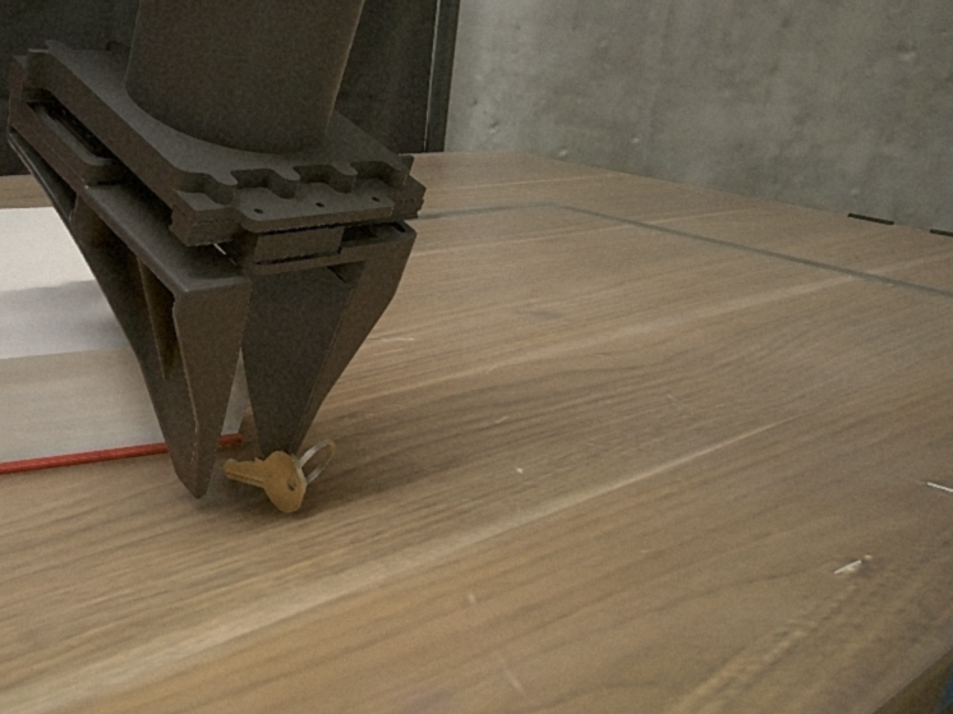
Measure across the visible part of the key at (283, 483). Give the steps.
True size ≈ 1.9 cm
Edges: (277, 450), (289, 512)
Size in pixels = sqrt((289 - 277)^2 + (512 - 450)^2) = 63 px
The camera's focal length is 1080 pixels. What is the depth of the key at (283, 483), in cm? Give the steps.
Depth = focal length * true size / size in pixels = 1080 * 1.9 / 63 = 32.6 cm
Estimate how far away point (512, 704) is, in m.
0.243
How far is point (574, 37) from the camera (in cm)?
112.3
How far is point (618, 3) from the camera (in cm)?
107.6
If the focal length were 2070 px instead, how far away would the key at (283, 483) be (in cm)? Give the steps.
Depth = focal length * true size / size in pixels = 2070 * 1.9 / 63 = 62.4 cm
